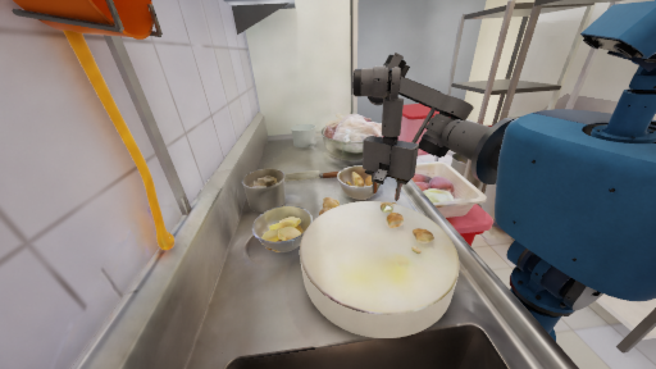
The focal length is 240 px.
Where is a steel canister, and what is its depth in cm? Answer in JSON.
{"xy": [264, 203], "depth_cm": 84.6}
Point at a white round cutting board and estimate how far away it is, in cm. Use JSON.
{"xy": [336, 259], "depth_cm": 54.9}
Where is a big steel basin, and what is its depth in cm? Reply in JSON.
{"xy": [351, 150], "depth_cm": 116.3}
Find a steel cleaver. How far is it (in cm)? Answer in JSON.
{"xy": [300, 176], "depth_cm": 109.2}
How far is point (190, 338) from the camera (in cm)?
46.8
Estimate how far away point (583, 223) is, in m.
0.372
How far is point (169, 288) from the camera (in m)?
0.421
